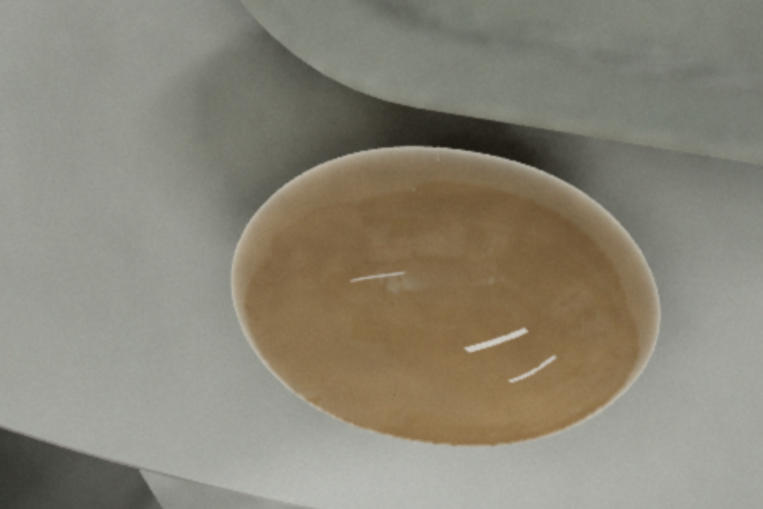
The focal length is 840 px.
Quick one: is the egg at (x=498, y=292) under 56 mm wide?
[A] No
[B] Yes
[B]
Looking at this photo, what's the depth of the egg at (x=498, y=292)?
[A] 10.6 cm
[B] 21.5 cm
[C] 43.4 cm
[A]
